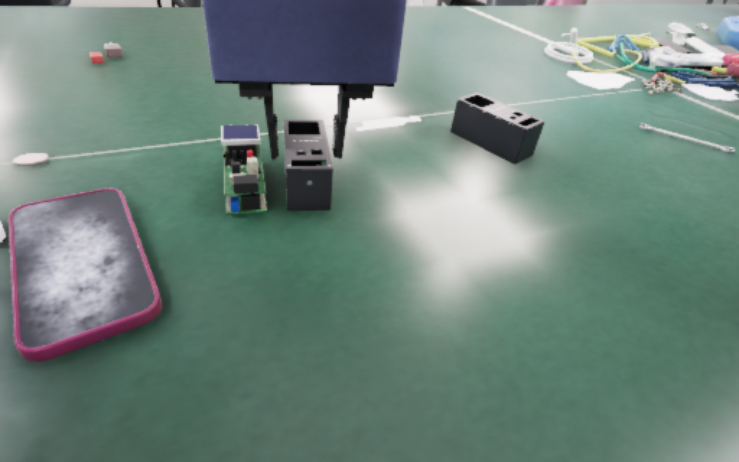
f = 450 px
closer to camera: the spot at pixel column 443, row 374 or the spot at pixel column 394, row 238?
Answer:
The spot at pixel column 443, row 374.
Between the white coiled cable @ column 572, row 45 and the green circuit board @ column 247, row 199, what's the distance?
Answer:
Around 826 millimetres.
the depth at the dark grey enclosure @ column 306, row 139?
Answer:
Around 420 millimetres.
What's the depth to the white coiled cable @ column 572, row 45?
Answer:
Around 924 millimetres.
Has the white paper scrap @ column 608, row 78 got more than 2000 millimetres of space between it and the camera? Return a boolean.
Answer:
False
closest to cam between the red cased phone @ column 64, row 298 and the green circuit board @ column 247, row 199?
Answer:
The red cased phone.
